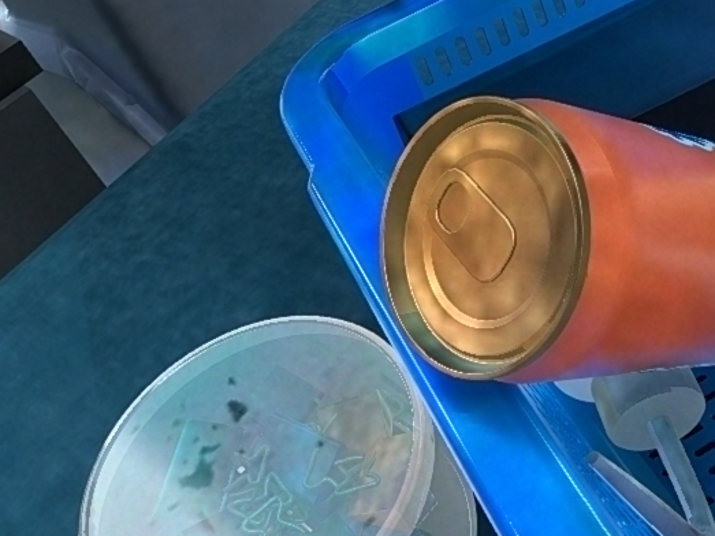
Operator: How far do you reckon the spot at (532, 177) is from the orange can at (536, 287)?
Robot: Approximately 20 mm
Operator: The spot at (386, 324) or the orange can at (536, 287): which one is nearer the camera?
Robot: The orange can at (536, 287)
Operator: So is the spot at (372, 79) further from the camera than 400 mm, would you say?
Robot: No
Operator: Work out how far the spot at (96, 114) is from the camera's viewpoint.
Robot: Approximately 756 mm
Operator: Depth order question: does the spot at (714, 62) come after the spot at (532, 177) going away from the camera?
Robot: Yes
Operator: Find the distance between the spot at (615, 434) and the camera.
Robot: Approximately 255 mm
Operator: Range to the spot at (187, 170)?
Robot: Approximately 475 mm
